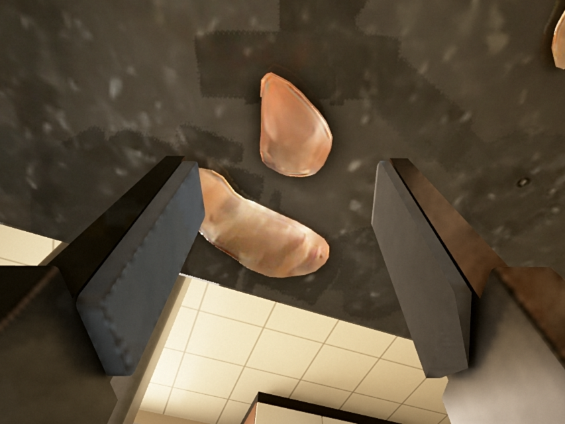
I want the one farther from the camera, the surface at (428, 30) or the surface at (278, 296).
the surface at (278, 296)
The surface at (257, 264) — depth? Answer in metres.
0.155m
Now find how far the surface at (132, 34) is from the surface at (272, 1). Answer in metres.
0.049m
